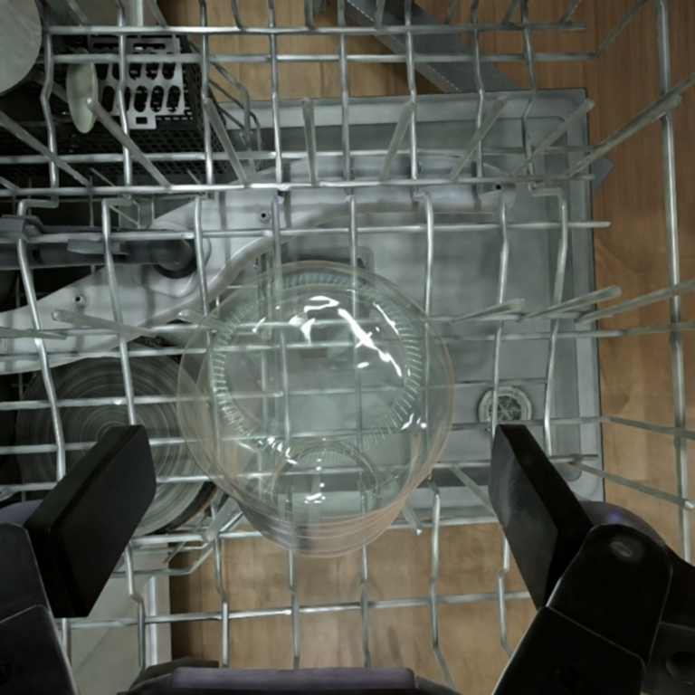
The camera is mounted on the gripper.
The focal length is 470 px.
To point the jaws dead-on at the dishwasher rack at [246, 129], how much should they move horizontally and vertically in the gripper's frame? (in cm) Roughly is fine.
9 left and 10 up
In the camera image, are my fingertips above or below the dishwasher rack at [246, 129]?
Below
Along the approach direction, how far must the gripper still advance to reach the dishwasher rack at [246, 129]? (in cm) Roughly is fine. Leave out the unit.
38
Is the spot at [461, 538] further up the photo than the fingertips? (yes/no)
No
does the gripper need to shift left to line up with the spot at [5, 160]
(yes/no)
Yes
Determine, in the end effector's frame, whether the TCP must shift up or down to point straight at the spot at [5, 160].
up
